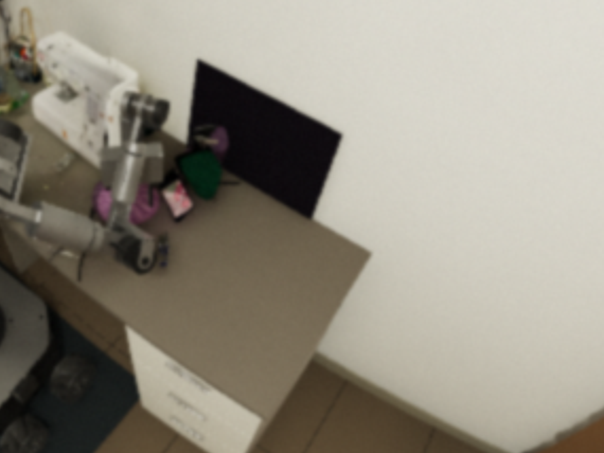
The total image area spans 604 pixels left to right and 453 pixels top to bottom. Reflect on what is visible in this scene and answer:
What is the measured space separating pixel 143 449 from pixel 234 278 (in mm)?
841

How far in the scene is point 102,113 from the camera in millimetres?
1233

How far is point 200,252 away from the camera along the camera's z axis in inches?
50.76

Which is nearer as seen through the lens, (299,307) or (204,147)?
(299,307)

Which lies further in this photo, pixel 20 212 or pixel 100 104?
pixel 100 104

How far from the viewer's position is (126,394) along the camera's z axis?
1707mm

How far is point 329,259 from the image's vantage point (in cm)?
136.8

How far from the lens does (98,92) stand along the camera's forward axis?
1.200 meters

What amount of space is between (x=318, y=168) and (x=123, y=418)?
115.3 centimetres

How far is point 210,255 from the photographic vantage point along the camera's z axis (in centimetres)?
129.3

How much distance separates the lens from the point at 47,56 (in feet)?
4.104

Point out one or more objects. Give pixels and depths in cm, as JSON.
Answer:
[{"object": "dark board", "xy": [272, 157], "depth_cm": 136.9}, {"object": "dark green pouch", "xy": [206, 180], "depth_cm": 133.1}]

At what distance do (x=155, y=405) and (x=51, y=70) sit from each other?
1097 mm

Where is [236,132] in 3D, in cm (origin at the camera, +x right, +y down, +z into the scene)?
(-18.6, -26.3, 137.9)

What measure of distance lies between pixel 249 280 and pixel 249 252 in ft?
0.286

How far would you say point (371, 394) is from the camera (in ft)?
6.325

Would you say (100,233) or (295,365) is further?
(295,365)

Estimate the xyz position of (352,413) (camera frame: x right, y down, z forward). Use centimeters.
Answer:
(19.2, 73.7, 186.0)
